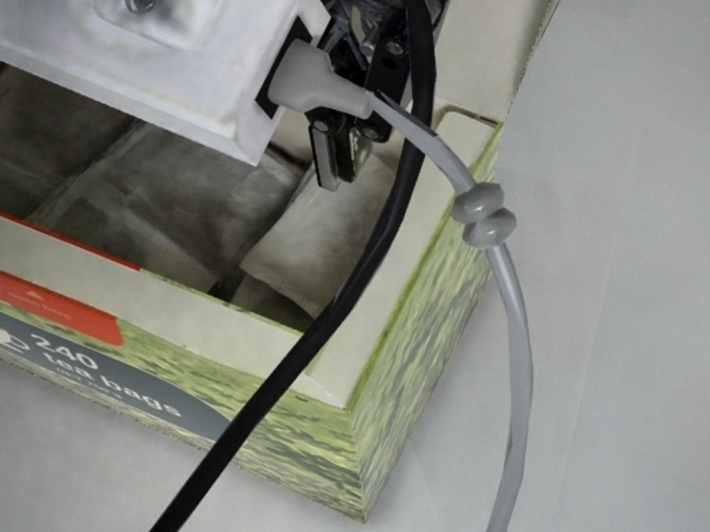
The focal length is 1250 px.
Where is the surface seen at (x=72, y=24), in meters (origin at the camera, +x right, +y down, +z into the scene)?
(-0.058, -0.049, 0.256)

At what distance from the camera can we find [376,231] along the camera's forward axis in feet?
0.991

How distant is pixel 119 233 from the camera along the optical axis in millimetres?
512

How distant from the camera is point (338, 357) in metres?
0.420

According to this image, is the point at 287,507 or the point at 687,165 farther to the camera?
the point at 687,165

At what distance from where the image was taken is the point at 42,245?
1.470ft

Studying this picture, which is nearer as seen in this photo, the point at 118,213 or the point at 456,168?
the point at 456,168

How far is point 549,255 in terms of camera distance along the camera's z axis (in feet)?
1.894

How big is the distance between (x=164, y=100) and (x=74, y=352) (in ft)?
0.841

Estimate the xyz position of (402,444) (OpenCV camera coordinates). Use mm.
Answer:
(20, 75, 525)

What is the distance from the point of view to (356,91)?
0.248m

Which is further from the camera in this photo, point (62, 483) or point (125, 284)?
point (62, 483)

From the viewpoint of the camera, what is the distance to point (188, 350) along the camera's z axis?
1.411 ft

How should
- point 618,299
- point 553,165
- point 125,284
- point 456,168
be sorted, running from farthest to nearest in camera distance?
point 553,165, point 618,299, point 125,284, point 456,168

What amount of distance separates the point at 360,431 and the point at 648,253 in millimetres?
200

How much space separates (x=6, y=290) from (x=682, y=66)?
1.162 feet

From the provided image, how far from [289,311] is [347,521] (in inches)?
3.77

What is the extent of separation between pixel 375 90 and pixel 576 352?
0.224 m

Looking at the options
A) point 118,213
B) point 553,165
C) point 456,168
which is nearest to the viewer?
point 456,168

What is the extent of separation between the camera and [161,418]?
1.690 feet

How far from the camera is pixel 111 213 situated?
515mm

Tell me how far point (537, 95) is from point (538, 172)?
0.150 feet

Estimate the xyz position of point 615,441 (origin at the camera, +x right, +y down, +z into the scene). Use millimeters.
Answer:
(110, 75, 531)
